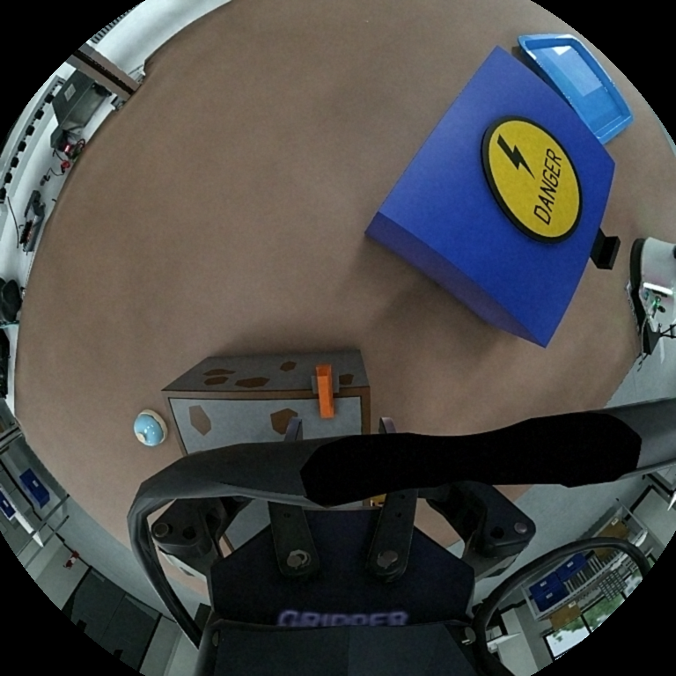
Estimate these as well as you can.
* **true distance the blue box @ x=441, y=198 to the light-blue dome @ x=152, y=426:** 512 mm
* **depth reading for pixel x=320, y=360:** 319 mm
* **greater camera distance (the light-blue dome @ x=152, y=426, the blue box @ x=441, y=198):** The light-blue dome
